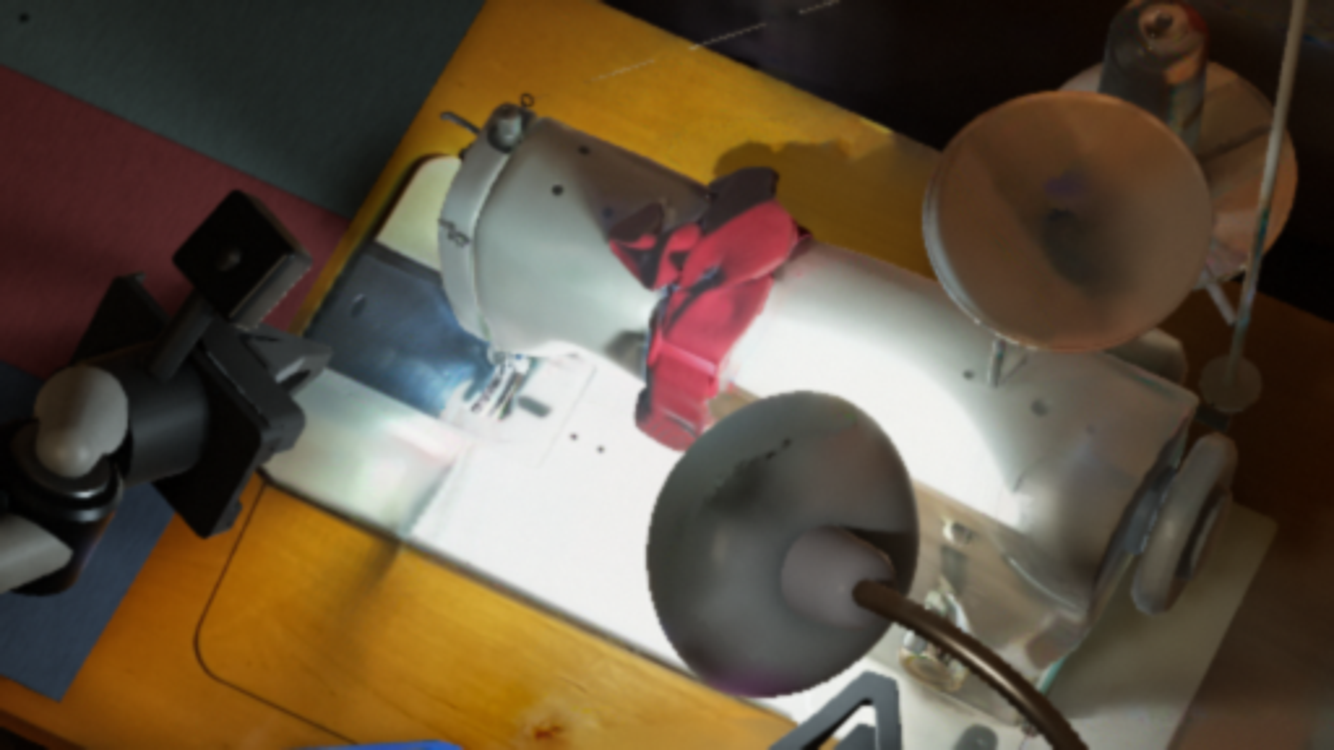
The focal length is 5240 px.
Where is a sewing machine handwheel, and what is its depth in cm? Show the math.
Location: (1202, 483)
Opposite edges: (1136, 607), (1222, 435)
Size in the image = sqrt((1222 - 1136)^2 + (607 - 435)^2) = 192 px
Physical size ≈ 7.8 cm
Distance from the camera = focal length * physical size / size in the image = 5240 * 7.8 / 192 = 212.9 cm
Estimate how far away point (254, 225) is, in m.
2.14
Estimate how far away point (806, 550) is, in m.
2.00
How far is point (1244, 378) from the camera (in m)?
2.32
